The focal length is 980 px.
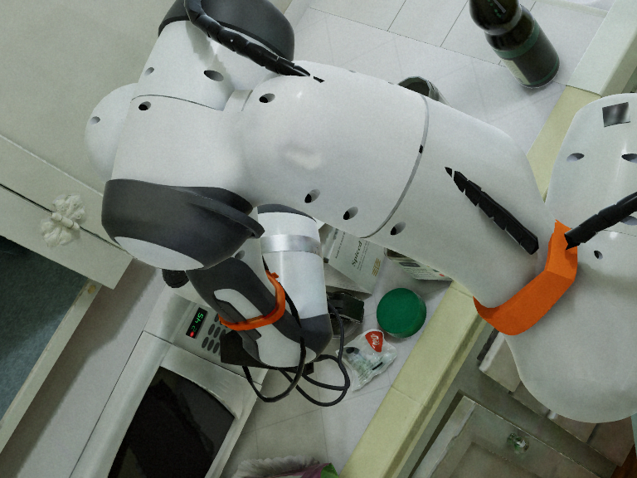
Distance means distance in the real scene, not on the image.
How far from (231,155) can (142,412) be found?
2.095 ft

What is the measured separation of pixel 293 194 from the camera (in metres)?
0.655

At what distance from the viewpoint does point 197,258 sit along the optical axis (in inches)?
27.28

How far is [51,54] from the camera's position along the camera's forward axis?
39.00 inches

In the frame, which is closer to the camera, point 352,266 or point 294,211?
point 294,211

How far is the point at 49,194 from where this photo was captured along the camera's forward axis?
3.434ft

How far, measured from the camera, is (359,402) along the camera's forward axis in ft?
4.352

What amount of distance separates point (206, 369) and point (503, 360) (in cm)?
42.5

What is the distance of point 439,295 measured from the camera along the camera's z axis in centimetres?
132.5

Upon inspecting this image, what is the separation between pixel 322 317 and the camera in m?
1.059

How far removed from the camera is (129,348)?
1.220 meters

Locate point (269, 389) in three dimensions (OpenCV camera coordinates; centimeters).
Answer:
(-7.1, 21.8, 141.1)

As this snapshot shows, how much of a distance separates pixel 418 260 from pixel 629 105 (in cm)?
20.1

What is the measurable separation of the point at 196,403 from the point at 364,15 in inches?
27.35

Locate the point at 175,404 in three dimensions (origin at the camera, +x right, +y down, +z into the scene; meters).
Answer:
(-0.185, 0.215, 1.263)

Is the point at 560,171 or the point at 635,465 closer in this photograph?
the point at 560,171

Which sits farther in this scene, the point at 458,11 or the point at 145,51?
the point at 458,11
